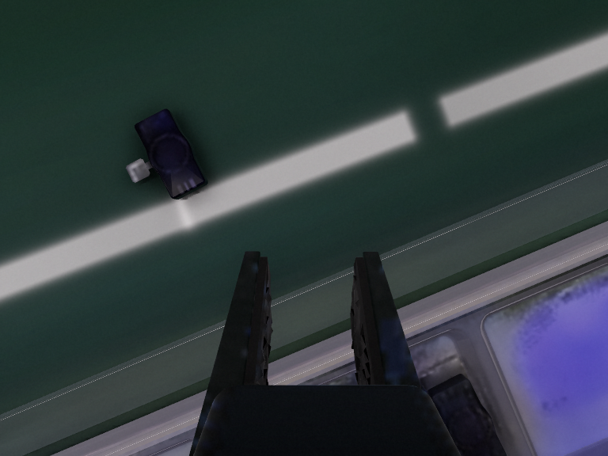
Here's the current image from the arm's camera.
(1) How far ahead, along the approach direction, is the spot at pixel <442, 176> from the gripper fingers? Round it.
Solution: Approx. 3 in.
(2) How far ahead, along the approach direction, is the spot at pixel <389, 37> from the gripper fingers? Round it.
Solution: Approx. 4 in.
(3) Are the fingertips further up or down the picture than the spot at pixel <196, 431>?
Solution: Up.
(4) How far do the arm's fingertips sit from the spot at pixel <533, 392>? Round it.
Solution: Approx. 4 in.
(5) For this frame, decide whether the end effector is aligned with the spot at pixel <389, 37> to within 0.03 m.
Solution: No.
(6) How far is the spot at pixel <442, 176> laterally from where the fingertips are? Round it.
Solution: 2 in right.
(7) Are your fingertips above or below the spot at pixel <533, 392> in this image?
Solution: Above.
